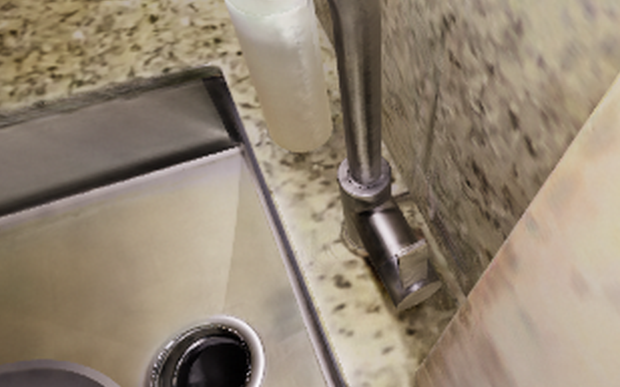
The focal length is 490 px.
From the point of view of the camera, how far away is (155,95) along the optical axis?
61.5cm

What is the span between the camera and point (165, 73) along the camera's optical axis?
59.0cm

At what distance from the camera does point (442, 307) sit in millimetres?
422

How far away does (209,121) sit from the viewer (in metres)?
0.671

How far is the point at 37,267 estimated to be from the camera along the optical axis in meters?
0.682

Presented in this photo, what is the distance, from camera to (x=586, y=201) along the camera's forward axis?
12.5 cm

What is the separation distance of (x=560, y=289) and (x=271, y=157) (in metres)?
0.393

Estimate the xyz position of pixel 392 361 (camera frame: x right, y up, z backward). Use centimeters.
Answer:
(7.4, -13.7, -41.0)

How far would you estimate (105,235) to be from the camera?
2.264 feet

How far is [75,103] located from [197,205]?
169 mm

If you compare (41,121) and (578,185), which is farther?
(41,121)

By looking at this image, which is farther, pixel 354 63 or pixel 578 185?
pixel 354 63

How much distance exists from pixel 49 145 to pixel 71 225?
0.348 feet

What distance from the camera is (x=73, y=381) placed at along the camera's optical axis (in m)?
0.510

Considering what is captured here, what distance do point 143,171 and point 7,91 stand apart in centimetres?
16.0

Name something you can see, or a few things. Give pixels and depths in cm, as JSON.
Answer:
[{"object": "soap bottle", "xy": [273, 35], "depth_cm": 38.2}, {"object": "faucet", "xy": [362, 217], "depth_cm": 39.0}]

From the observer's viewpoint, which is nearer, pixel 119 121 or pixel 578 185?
pixel 578 185

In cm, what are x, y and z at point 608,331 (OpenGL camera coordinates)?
(9.1, -4.4, -13.1)
